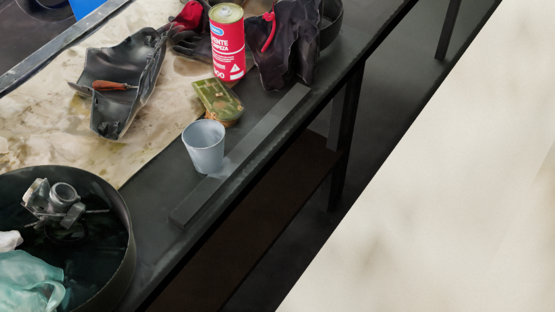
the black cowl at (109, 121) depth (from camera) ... 158 centimetres.
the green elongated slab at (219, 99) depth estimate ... 163 centimetres.
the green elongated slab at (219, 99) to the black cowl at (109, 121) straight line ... 27 centimetres.
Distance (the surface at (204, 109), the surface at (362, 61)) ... 48 centimetres.
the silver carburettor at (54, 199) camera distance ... 130 centimetres.
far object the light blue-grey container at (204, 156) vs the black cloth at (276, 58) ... The black cloth.
